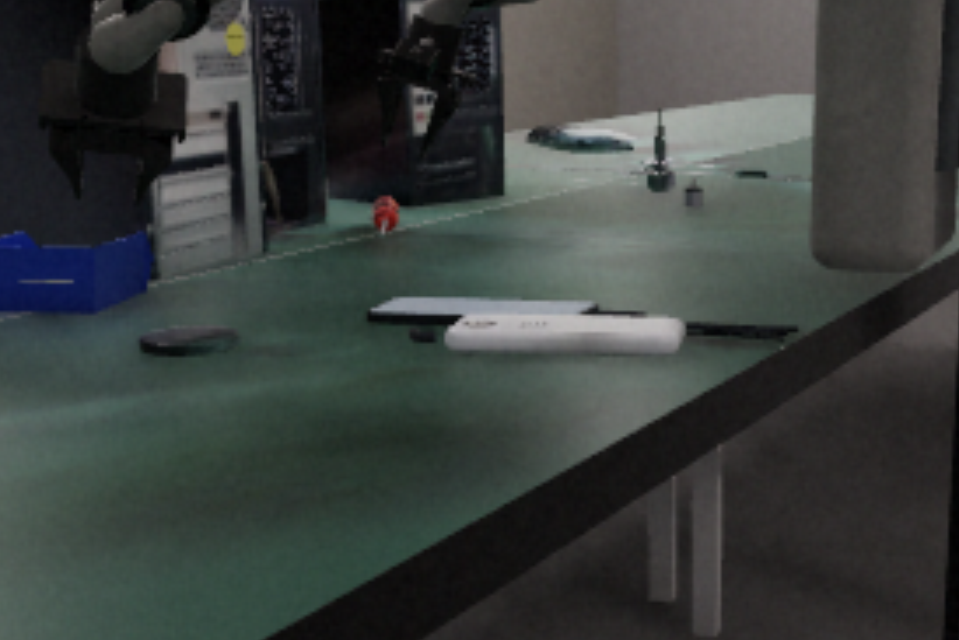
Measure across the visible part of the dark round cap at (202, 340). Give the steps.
Actual span ≈ 6.8 cm
Endpoints: (140, 340), (240, 340)
Span in the image = 240 - 140 = 100 px
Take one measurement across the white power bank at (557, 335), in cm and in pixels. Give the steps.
Actual span ≈ 16.6 cm
Endpoints: (444, 335), (686, 335)
Span in the image = 686 - 444 = 242 px
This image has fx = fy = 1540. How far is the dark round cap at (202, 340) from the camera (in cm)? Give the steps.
Distance = focal length × actual span / span in the image = 1540 × 6.8 / 100 = 104.7 cm
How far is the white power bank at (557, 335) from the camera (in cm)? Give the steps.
Distance = focal length × actual span / span in the image = 1540 × 16.6 / 242 = 105.6 cm
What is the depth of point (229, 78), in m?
1.46
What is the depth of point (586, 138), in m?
2.61
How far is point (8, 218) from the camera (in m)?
1.45
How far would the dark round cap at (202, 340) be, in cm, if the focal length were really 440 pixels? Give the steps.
Distance = focal length × actual span / span in the image = 440 × 6.8 / 100 = 29.9 cm
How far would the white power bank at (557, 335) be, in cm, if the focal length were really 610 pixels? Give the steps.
Distance = focal length × actual span / span in the image = 610 × 16.6 / 242 = 41.8 cm
